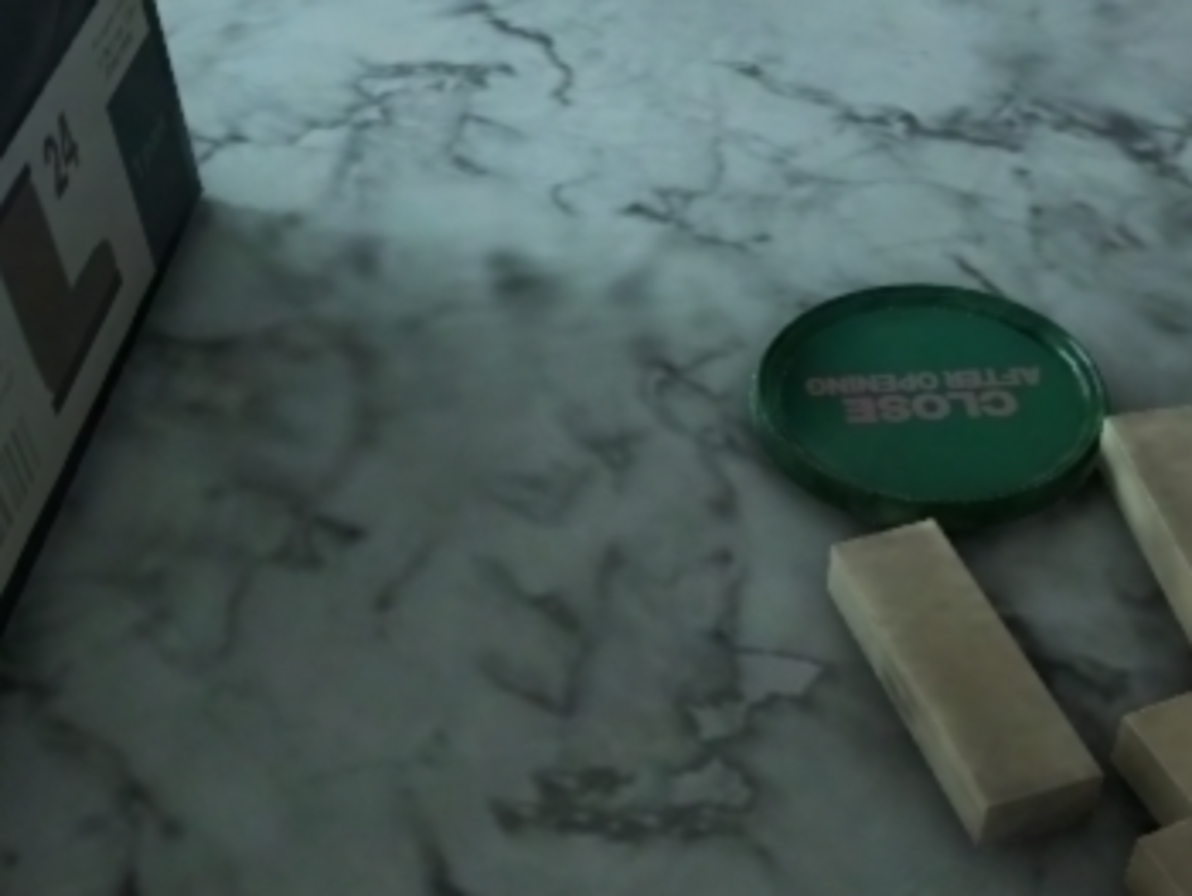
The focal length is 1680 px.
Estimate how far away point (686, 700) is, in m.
0.361
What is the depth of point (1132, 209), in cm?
47.7
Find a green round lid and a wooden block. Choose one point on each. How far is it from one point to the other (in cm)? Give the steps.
Green round lid: at (849, 396), depth: about 42.1 cm
Wooden block: at (992, 686), depth: about 33.9 cm
Offset in the image plane: about 6.7 cm
Depth offset = 42.1 - 33.9 = 8.2 cm
Total distance = sqrt(offset in the image plane^2 + depth offset^2) = sqrt(6.7^2 + 8.2^2) = 10.6 cm
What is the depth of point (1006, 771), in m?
0.324
